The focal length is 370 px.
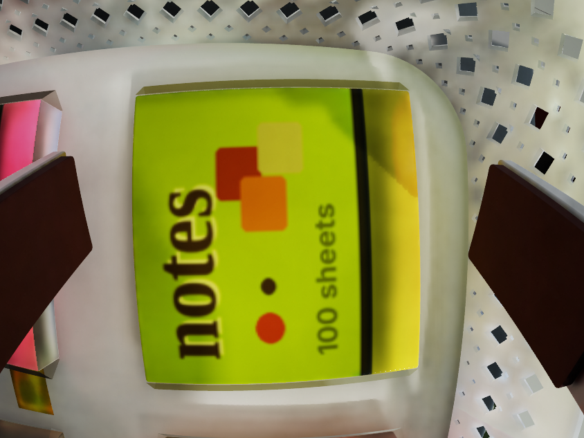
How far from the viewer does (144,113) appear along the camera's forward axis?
0.089 metres

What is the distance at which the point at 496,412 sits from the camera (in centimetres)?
9.0

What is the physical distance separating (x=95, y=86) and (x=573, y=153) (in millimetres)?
140

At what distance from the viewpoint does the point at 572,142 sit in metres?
0.070

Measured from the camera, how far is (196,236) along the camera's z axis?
0.089 meters

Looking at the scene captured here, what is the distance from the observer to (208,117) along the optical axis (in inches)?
3.54

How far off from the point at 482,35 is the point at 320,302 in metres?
0.086

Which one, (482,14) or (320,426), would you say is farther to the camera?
(320,426)

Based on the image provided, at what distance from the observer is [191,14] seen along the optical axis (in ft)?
0.301

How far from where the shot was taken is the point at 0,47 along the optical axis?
90 millimetres

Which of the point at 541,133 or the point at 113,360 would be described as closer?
the point at 541,133

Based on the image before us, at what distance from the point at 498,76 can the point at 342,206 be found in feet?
0.198

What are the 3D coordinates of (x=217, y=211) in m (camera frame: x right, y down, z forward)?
(-0.019, -0.002, 0.090)

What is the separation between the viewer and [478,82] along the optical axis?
0.096 m

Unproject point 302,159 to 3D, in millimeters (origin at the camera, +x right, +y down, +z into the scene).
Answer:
(3, -15, 92)

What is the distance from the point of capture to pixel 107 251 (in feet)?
0.332

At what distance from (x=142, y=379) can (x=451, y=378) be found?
0.333 ft

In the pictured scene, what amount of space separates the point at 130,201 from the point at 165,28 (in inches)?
2.12

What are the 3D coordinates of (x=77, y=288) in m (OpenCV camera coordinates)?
(-0.068, 0.022, 0.100)

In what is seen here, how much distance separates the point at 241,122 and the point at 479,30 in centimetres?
7.1
